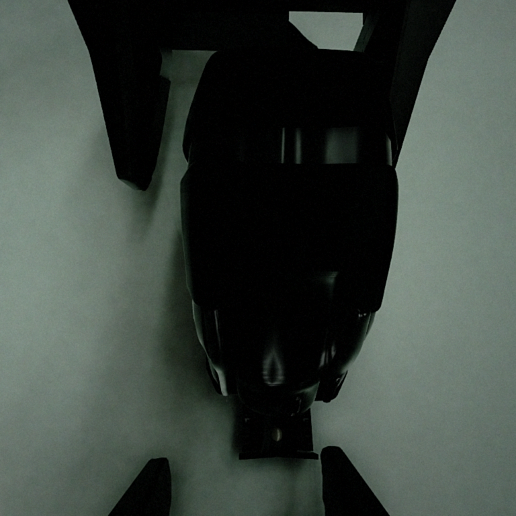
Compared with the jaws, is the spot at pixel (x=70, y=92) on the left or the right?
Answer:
left
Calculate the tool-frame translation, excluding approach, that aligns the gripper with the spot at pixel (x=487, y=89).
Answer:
14.3cm right; 11.7cm up
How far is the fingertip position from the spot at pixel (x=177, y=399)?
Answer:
approximately 3.6cm
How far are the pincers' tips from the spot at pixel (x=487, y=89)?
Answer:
approximately 22.8cm
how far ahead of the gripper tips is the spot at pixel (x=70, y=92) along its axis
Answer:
approximately 14.4cm
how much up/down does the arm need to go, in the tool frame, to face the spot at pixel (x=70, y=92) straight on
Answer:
11.6cm up
